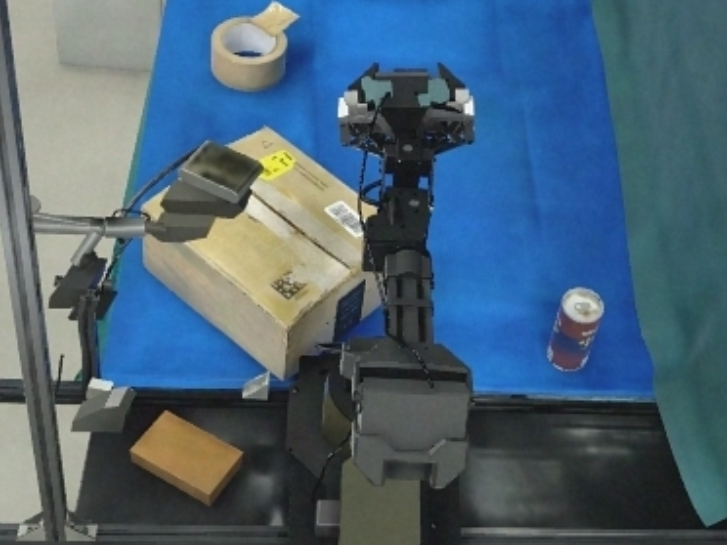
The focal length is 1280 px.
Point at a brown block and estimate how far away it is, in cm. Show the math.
Pixel: (180, 463)
Edge pixels: (144, 432), (228, 480)
Span in the image = √((228 − 144)² + (480 − 432)²) = 97 px
Real span ≈ 10.8 cm
Depth = focal length × real span / span in the image = 1280 × 10.8 / 97 = 142.5 cm
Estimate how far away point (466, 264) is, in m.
1.706
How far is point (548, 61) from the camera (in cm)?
203.8
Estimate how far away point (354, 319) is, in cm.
158.8
